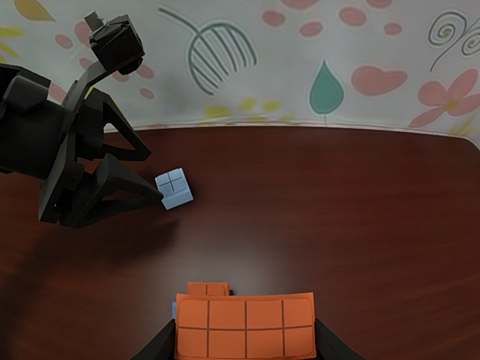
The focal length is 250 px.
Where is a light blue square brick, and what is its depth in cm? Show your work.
Pixel: (176, 187)
Edges: (166, 172), (179, 204)
Size in pixels = √((179 − 166)² + (204 − 172)²) = 35 px
Physical size ≈ 3.7 cm
Distance = focal length × physical size ÷ size in pixels = 250 × 3.7 ÷ 35 = 26.4 cm
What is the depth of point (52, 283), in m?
0.21
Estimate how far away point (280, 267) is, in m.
0.22
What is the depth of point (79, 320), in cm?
18.7
